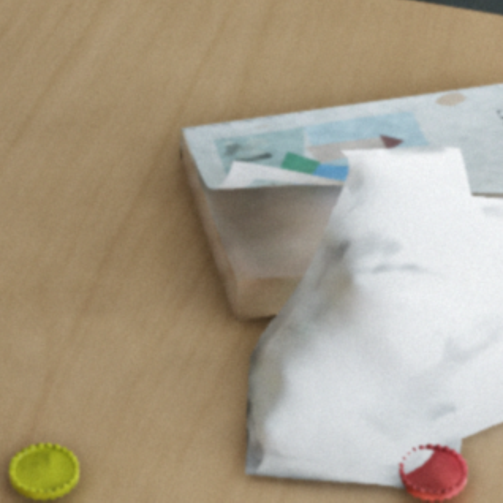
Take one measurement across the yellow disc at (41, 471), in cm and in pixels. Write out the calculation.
Physical size ≈ 3.2 cm
Edges: (9, 471), (79, 471)
Apparent size = 79 - 9 = 70 px
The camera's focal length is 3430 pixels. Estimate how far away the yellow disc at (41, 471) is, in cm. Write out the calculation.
Distance from the camera = focal length * physical size / apparent size = 3430 * 3.2 / 70 = 156.8 cm
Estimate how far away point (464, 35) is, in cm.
186.6
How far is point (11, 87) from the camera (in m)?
1.817
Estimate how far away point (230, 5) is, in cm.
187.8
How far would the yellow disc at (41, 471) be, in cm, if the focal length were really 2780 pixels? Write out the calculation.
Distance from the camera = focal length * physical size / apparent size = 2780 * 3.2 / 70 = 127.1 cm
